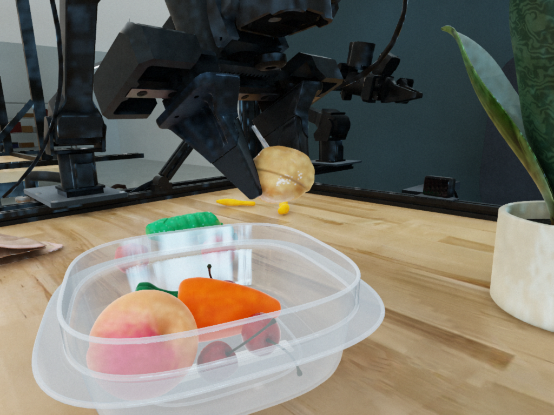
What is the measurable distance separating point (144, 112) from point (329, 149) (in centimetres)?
88.6

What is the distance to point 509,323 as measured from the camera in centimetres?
26.4

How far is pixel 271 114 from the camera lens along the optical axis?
0.978 ft

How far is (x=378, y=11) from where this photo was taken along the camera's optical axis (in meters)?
1.741

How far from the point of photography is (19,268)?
1.292 ft

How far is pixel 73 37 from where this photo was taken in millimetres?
521

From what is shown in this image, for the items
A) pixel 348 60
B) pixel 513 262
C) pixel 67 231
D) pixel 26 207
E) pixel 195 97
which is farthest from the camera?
pixel 348 60

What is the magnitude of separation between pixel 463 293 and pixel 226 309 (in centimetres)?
19.9

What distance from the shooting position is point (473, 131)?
1532 millimetres

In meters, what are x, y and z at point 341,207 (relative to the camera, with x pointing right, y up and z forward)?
(0.107, 0.000, 0.631)

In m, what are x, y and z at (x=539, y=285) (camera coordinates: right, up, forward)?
(0.173, -0.052, 0.252)

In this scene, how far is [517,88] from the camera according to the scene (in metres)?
1.240

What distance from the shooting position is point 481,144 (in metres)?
1.519

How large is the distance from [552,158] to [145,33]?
26.1 cm

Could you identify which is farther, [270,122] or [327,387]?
[270,122]

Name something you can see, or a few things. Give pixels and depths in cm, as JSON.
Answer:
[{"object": "pink cloth", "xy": [10, 246], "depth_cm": 39.7}, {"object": "tan produce", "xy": [277, 171], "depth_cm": 23.7}]

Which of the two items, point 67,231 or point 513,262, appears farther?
point 67,231

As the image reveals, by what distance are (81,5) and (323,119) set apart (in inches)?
27.19
